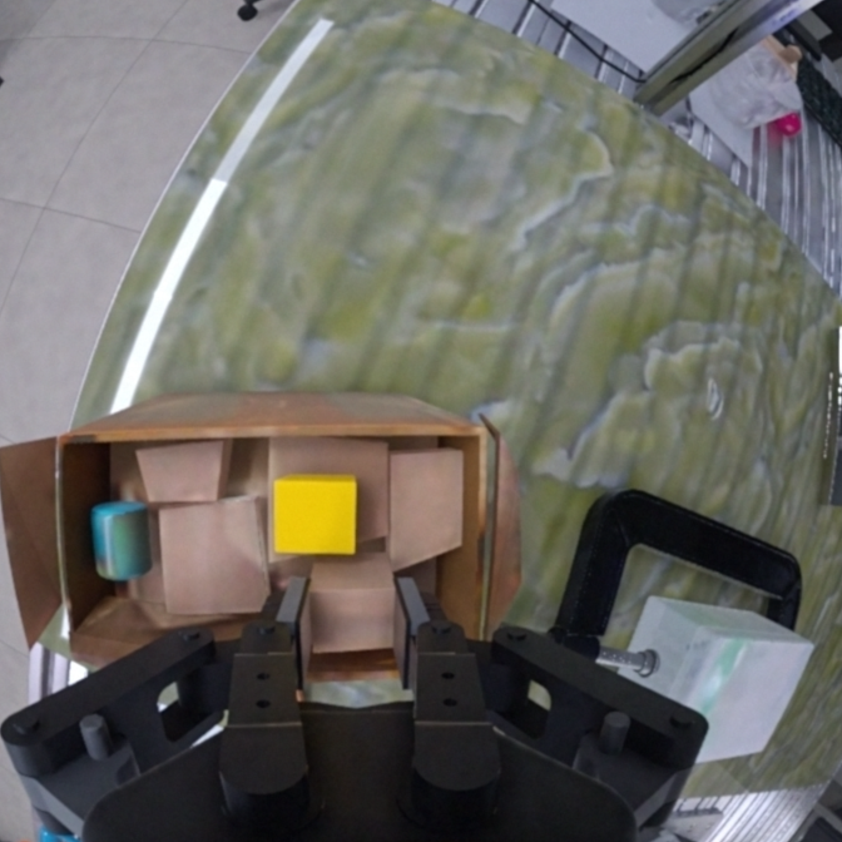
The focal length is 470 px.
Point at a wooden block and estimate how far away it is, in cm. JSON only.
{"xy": [187, 481], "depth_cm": 16.8}
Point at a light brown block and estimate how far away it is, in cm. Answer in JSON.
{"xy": [337, 622], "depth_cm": 14.5}
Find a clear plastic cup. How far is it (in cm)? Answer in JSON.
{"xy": [757, 94], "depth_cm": 22.8}
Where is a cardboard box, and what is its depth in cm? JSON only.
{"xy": [110, 625], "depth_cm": 16.3}
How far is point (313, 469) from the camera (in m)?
0.17
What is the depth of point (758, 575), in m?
0.32
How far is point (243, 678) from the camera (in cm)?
7.9
